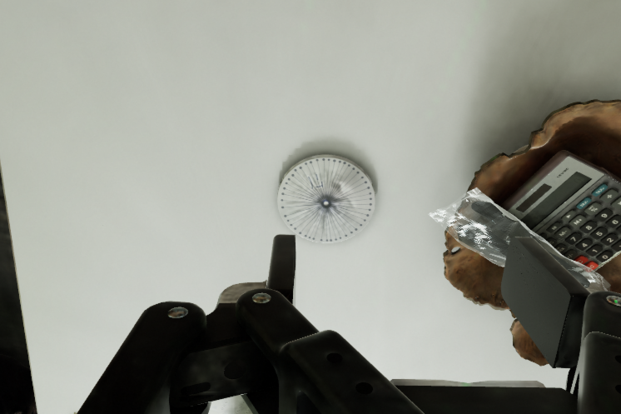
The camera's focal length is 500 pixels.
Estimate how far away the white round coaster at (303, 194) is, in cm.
52.0
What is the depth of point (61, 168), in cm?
53.8
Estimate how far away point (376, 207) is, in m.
0.537
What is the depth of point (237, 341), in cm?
11.1
